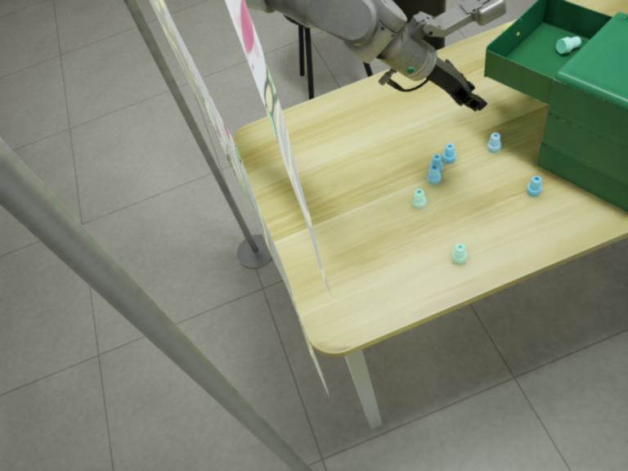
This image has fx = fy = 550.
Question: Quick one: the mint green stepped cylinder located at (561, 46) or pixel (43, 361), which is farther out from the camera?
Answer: pixel (43, 361)

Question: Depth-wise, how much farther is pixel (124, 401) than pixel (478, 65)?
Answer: 50 cm

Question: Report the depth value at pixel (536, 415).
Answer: 152 cm

